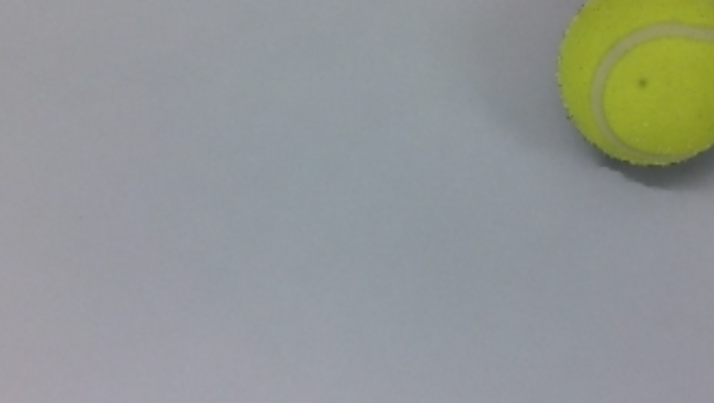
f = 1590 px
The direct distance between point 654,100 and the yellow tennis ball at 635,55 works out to 1.7 cm.
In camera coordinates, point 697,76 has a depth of 53.1 cm.
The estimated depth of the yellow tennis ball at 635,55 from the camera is 53.2 cm.
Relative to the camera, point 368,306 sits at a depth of 57.5 cm.
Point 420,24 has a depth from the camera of 61.6 cm.
